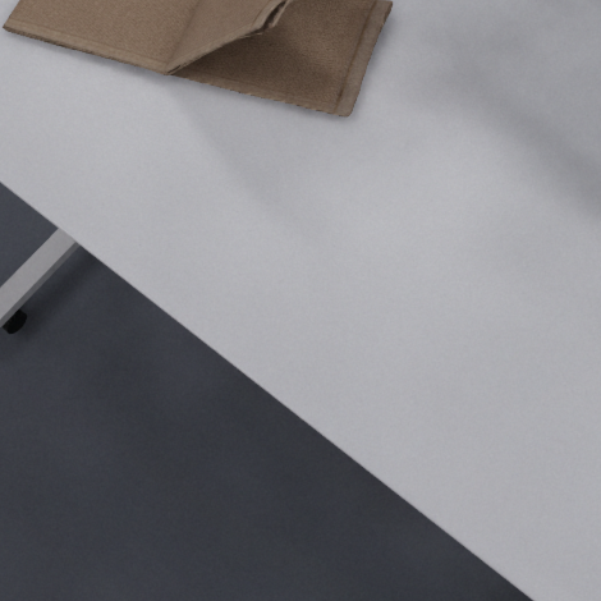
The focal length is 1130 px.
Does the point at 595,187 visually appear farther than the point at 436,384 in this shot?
Yes

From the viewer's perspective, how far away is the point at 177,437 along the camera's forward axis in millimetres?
1840

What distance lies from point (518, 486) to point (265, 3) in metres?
0.490

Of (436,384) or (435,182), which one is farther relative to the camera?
(435,182)

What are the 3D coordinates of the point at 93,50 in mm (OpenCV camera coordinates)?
(-220, -265, 1180)

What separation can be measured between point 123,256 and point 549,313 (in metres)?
0.403

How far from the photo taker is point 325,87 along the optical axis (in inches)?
45.43

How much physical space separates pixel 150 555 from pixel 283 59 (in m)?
0.891

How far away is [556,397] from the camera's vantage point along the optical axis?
3.306 ft

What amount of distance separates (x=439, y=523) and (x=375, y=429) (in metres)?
0.096

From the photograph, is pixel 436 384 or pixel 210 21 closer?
pixel 436 384

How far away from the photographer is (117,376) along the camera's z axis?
188.9 cm

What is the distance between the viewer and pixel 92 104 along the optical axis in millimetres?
1164

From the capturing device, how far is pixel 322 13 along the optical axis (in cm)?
119.8

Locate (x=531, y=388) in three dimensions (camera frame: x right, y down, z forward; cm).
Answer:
(20.4, 7.6, 101.2)

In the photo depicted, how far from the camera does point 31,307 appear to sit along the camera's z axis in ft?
6.395

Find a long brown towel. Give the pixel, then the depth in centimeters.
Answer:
[99, 3], 120.6 centimeters

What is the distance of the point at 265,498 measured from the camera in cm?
179.4
